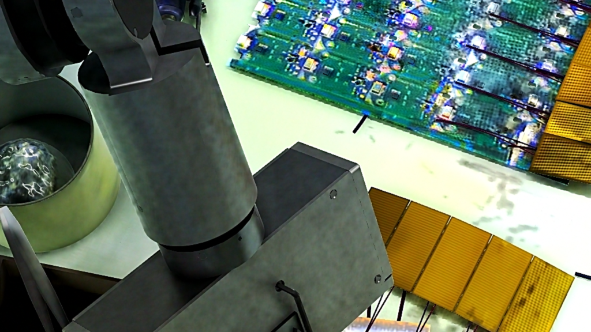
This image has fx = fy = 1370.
[INFO] distance camera to pixel (447,82): 80.6 cm
[INFO] distance camera to pixel (176,36): 55.1 cm
[INFO] distance camera to pixel (166,220): 56.3 cm
[INFO] distance camera to pixel (472,30): 82.2 cm
[INFO] distance camera to pixel (449,267): 74.6 cm
[INFO] distance camera to pixel (13,10): 50.0 cm
